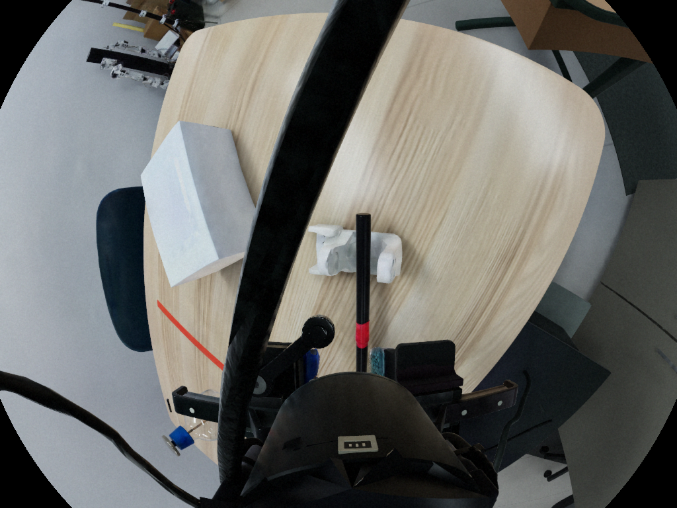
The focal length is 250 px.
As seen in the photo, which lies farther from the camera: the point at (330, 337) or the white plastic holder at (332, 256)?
The white plastic holder at (332, 256).

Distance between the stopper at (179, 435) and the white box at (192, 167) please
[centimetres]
43 cm.

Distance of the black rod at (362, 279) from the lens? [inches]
8 in.

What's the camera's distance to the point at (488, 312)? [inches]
8 in.

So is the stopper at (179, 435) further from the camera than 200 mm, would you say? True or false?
True.

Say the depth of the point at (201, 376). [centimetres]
43 cm.

